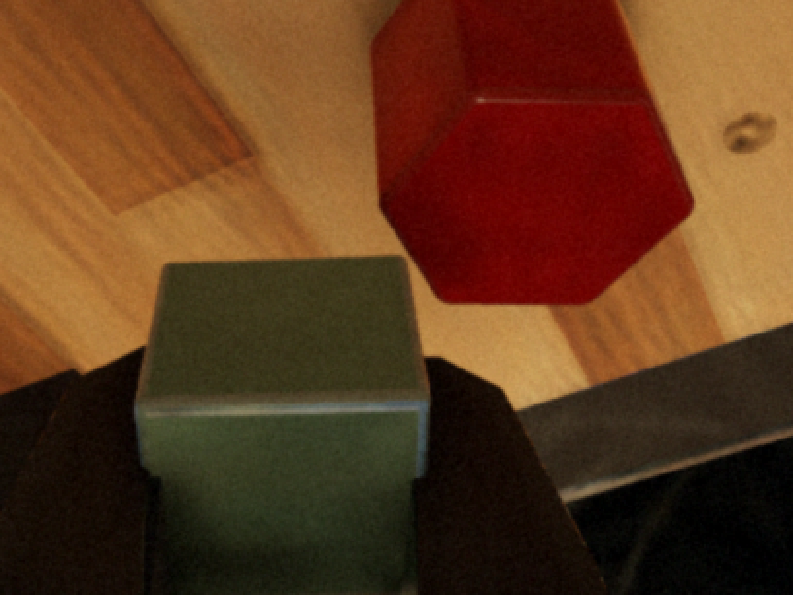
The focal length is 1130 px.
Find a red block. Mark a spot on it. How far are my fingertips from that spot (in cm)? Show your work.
Where the fingertips would meet: pixel (286, 419), depth ≈ 13.7 cm
Red block: pixel (535, 166), depth ≈ 14.5 cm
Ahead = object depth - fingertip depth = 14.5 - 13.7 = 0.8 cm
Right of the fingertips ≈ 3.2 cm
Down from the fingertips ≈ -3.1 cm
Total distance = √(ahead² + right² + down²) = √(0.8² + 3.2² + (-3.1)²) = 4.5 cm
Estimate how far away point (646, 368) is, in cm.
23.6
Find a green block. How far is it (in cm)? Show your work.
Location: (298, 496)
Edges: (136, 431), (429, 424)
Apparent size = √((429 - 136)² + (431 - 424)²) = 293 px
Real size ≈ 2.9 cm
Distance from the camera = focal length × real size / apparent size = 1130 × 2.9 / 293 = 11.2 cm
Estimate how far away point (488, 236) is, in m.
0.154
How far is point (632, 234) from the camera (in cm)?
15.4
